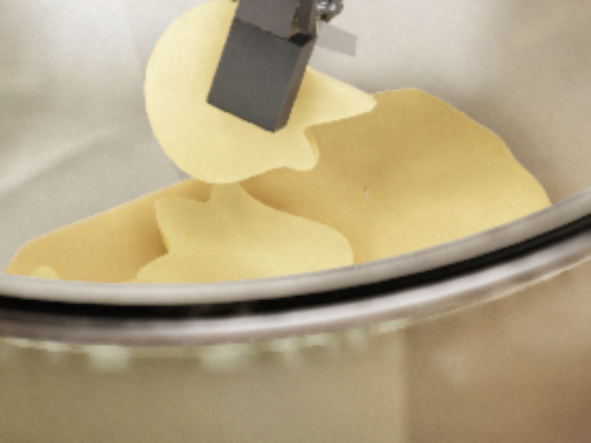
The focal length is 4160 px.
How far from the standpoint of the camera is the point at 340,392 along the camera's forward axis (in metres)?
0.71

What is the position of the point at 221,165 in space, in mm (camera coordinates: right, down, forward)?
(-14, -11, 808)

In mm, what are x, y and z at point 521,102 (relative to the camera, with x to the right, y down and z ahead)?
(48, -25, 880)

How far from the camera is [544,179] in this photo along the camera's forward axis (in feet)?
2.86

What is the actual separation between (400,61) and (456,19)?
16 mm

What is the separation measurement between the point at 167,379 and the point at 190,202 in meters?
0.14

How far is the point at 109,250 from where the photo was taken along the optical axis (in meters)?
0.84

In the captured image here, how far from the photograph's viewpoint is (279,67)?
2.594ft

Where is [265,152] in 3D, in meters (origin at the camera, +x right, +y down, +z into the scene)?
(-0.006, -0.013, 0.804)

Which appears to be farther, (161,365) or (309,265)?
(309,265)

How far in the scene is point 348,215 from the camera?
2.766 ft

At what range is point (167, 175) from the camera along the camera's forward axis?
0.89 meters

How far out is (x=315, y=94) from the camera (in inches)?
31.43

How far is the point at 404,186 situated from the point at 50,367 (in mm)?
160

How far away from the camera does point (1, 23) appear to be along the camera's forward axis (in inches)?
35.00

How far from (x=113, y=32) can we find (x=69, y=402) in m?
0.20

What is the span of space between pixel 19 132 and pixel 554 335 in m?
0.20

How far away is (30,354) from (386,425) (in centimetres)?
6.3

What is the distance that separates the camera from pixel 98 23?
897 millimetres
